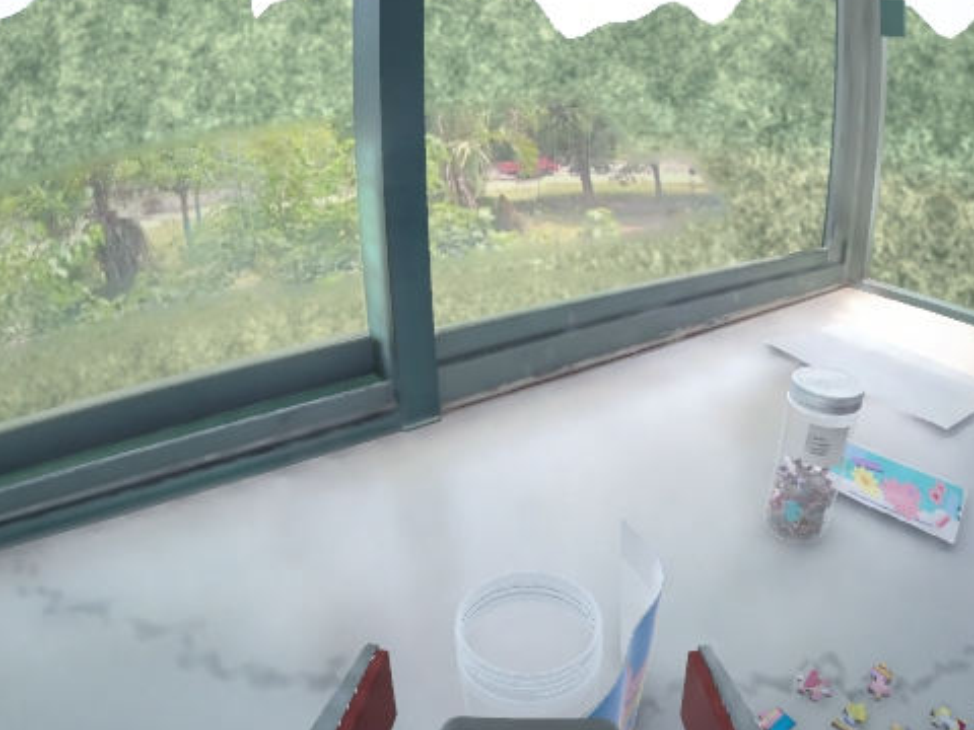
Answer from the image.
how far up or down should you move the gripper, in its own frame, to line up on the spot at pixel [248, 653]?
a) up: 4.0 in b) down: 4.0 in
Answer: b
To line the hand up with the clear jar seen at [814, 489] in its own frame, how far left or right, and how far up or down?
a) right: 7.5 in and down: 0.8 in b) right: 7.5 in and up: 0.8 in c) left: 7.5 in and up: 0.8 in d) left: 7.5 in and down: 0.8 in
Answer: a
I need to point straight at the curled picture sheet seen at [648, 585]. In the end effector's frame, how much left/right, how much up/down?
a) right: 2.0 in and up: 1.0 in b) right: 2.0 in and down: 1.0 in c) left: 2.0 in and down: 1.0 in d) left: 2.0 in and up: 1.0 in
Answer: b
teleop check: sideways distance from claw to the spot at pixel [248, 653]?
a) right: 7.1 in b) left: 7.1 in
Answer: b
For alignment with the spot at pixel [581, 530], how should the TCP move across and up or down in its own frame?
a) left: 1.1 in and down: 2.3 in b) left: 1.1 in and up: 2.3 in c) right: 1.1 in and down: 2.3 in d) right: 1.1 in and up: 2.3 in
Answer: c
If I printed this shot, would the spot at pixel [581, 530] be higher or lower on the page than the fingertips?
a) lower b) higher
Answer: b
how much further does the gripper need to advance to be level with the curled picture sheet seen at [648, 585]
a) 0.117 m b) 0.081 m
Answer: a
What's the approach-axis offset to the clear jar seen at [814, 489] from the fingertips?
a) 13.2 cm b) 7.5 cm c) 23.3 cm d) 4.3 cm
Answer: c
